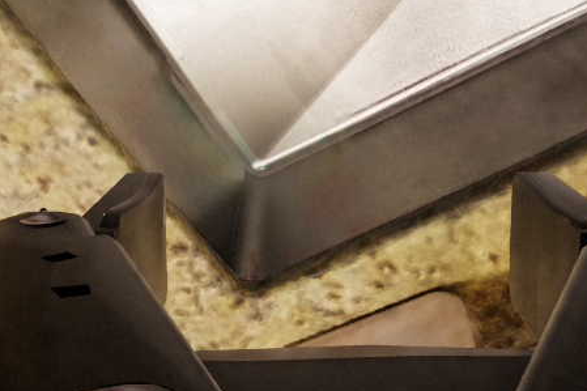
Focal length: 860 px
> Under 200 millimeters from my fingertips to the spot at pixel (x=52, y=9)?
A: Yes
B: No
B: No
